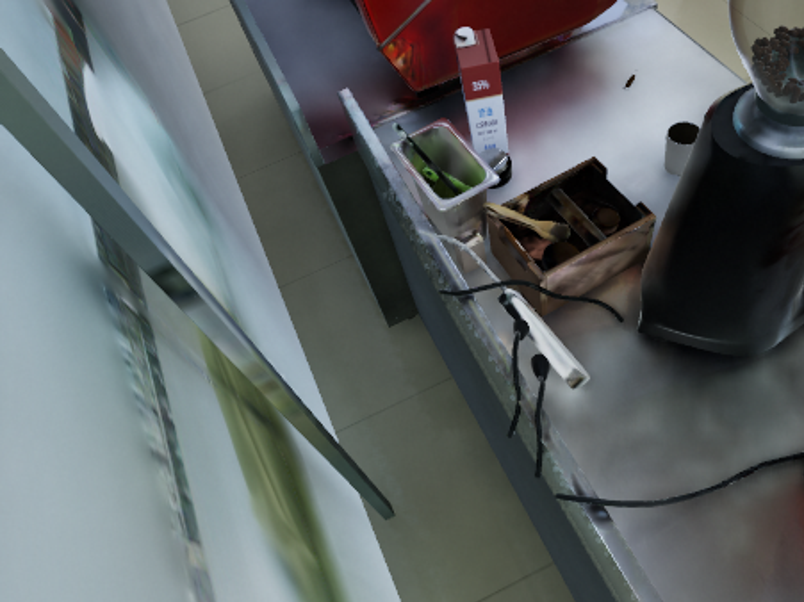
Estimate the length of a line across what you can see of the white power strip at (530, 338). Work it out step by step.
True size ≈ 17.0 cm
Edge pixels: (497, 299), (574, 389)
Size in pixels = sqrt((574 - 497)^2 + (389 - 299)^2) = 118 px
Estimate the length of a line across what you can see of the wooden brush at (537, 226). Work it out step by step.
True size ≈ 13.9 cm
Edge pixels: (483, 210), (568, 235)
Size in pixels = sqrt((568 - 483)^2 + (235 - 210)^2) = 89 px
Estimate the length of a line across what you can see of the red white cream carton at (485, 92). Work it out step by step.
True size ≈ 6.6 cm
Edge pixels: (463, 97), (502, 90)
Size in pixels = sqrt((502 - 463)^2 + (97 - 90)^2) = 40 px
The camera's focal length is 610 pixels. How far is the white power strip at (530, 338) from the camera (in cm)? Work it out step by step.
Depth = focal length * true size / size in pixels = 610 * 17.0 / 118 = 87.9 cm
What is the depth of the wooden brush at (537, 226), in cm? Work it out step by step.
Depth = focal length * true size / size in pixels = 610 * 13.9 / 89 = 95.3 cm
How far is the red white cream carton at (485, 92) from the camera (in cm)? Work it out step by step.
Depth = focal length * true size / size in pixels = 610 * 6.6 / 40 = 100.7 cm
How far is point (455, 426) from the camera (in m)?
1.760
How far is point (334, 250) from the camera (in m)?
2.150
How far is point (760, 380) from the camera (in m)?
0.868
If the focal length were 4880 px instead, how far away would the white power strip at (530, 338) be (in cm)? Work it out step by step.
Depth = focal length * true size / size in pixels = 4880 * 17.0 / 118 = 703.1 cm
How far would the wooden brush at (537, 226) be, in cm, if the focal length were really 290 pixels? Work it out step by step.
Depth = focal length * true size / size in pixels = 290 * 13.9 / 89 = 45.3 cm
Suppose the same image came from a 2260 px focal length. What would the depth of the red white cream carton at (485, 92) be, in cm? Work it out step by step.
Depth = focal length * true size / size in pixels = 2260 * 6.6 / 40 = 372.9 cm
